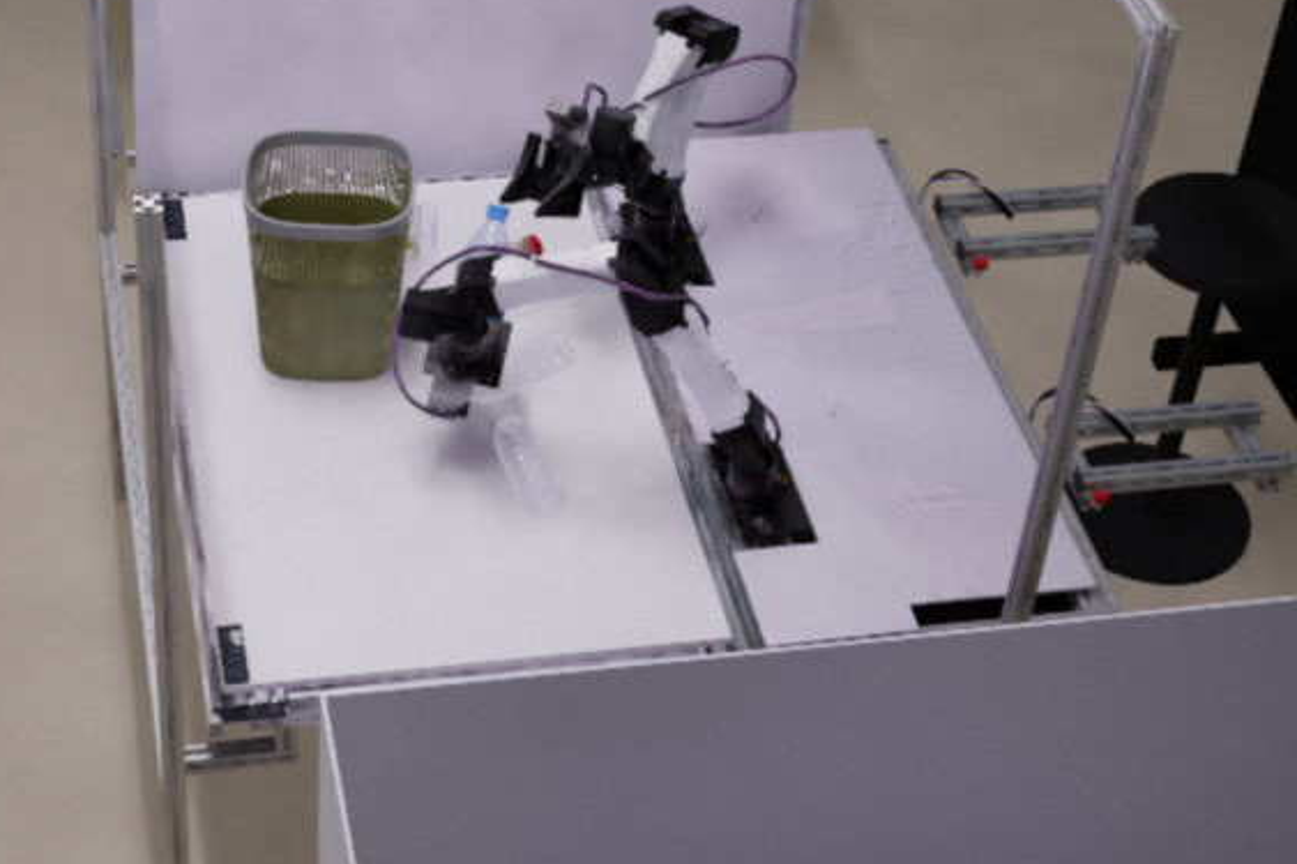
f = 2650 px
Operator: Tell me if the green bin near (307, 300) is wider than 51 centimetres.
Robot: Nope.
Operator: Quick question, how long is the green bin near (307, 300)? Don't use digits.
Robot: Thirty-eight centimetres.
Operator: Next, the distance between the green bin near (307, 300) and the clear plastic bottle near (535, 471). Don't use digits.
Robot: Forty-three centimetres.
